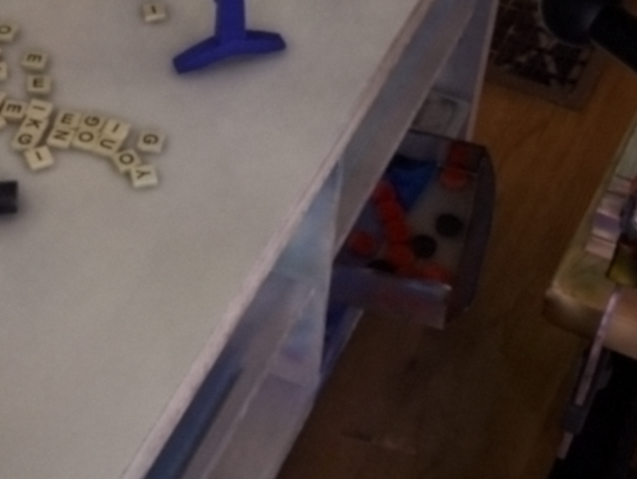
**Question:** Give me the depth of the spot at (121, 447).
**Answer:** Approximately 87.7 centimeters

**Question:** Looking at this photo, what's the depth of the spot at (135, 451)?
**Answer:** Approximately 87.5 centimeters

**Question:** From where this photo was taken, how far away is the spot at (383, 147)?
**Answer:** Approximately 152.4 centimeters

**Question:** What's the straight distance from the spot at (36, 307) over to the spot at (181, 48)?
**Answer:** Approximately 30.6 centimeters

**Question:** Now determine: the spot at (181, 48) or the spot at (36, 307), which is farther from the camera?
**Answer:** The spot at (181, 48)

**Question:** Camera-wise, the spot at (533, 68) or the spot at (80, 432), which is closer?
**Answer:** The spot at (80, 432)

**Question:** What distance separates the spot at (533, 68) from the spot at (383, 147)?
**Answer:** Approximately 67.9 centimeters

**Question:** Kindly provide the distance between the spot at (135, 451) and the spot at (121, 447).
**Answer:** Approximately 0.9 centimeters

